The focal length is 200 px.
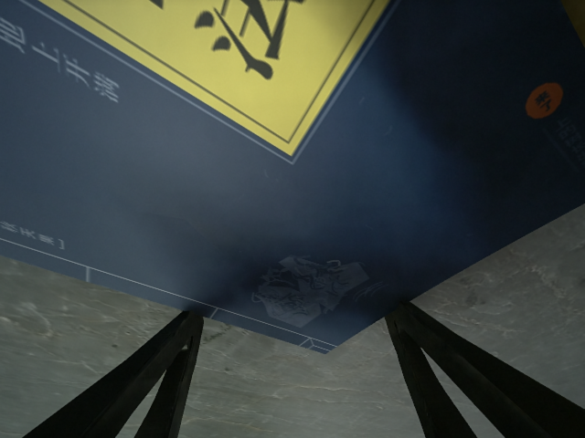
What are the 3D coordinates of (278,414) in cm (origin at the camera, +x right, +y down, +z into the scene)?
(-1.2, 16.8, 16.9)

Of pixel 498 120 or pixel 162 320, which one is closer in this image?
pixel 498 120

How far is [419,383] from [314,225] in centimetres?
7.5

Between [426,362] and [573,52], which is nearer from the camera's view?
[573,52]

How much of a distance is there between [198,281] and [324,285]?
4.9 cm

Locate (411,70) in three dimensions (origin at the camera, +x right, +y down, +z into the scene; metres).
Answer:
(0.023, -0.028, 0.037)

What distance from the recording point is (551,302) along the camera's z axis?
0.359 feet

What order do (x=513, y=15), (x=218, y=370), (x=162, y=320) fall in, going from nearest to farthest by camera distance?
(x=513, y=15), (x=162, y=320), (x=218, y=370)

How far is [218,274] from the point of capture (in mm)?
73

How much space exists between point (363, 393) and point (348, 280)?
0.472 ft

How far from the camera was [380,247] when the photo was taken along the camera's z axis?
0.066 meters

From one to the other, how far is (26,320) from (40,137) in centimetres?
11.4

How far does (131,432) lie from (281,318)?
212 mm

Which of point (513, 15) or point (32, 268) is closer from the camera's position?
point (513, 15)

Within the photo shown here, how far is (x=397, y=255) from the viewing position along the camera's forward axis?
6.8 cm

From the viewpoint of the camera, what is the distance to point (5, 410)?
14.3 centimetres

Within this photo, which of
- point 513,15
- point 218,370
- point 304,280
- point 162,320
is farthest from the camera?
point 218,370

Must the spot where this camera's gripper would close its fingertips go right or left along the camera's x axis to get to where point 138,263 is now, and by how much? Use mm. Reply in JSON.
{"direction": "left", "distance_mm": 55}

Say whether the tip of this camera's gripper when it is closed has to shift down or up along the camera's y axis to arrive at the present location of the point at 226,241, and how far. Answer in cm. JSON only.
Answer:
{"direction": "up", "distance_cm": 3.7}

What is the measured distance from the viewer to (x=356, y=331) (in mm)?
98

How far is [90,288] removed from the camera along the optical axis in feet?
0.292

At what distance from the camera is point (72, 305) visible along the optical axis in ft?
0.307

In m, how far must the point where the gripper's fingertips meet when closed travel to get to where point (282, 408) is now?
0.131

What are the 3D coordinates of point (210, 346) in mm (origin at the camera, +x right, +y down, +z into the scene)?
(-48, 74, 115)

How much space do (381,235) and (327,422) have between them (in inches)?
8.69

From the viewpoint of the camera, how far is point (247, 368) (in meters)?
0.129

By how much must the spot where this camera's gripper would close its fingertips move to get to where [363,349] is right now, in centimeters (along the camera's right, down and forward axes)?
(4.4, 3.7, 2.8)
